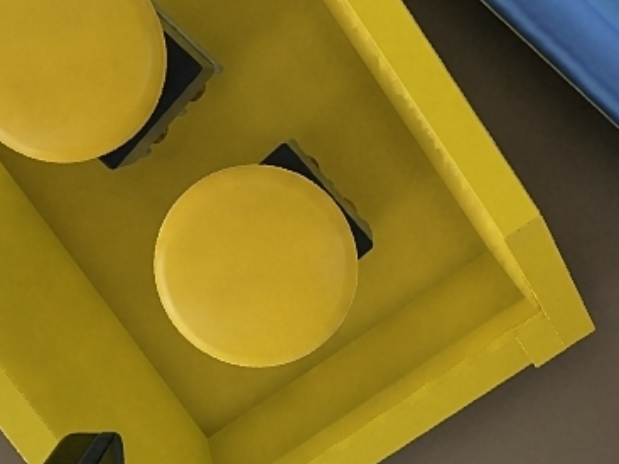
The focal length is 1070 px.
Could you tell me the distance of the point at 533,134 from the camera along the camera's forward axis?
0.276 metres

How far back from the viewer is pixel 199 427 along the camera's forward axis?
0.286 m

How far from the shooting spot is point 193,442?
0.275 meters

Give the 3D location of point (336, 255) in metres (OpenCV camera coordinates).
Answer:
(0.005, 0.005, 0.206)

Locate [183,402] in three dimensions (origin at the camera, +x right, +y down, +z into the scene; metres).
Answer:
(-0.034, 0.046, 0.285)

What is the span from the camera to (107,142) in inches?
8.12

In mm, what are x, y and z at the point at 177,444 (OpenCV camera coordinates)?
(-33, 53, 265)

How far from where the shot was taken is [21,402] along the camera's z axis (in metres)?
0.210

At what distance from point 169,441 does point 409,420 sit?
59 mm

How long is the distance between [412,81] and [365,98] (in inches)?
2.91

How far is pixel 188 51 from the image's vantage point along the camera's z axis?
0.769 feet

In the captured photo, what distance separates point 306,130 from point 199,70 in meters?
0.049

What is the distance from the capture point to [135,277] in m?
0.281

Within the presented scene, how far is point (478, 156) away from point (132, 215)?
0.363 ft

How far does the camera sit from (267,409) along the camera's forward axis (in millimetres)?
281

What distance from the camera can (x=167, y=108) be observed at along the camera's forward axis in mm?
233
